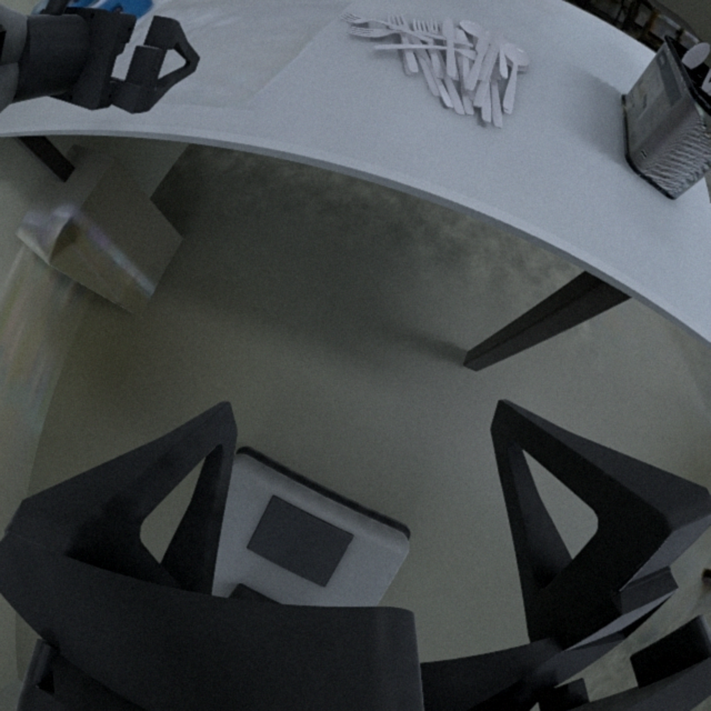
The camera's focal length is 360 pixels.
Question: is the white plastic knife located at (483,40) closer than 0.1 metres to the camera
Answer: Nope

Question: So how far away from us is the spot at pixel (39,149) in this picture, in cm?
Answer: The camera is 49.6 centimetres from the spot at pixel (39,149).

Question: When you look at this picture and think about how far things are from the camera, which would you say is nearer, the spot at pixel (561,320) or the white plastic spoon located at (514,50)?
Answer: That would be the white plastic spoon located at (514,50).

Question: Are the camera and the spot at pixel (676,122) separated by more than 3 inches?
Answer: Yep

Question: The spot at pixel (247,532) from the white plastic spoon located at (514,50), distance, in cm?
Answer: Best guess: 98.5 centimetres.

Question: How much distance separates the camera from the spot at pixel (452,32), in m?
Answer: About 0.294 metres from the camera.

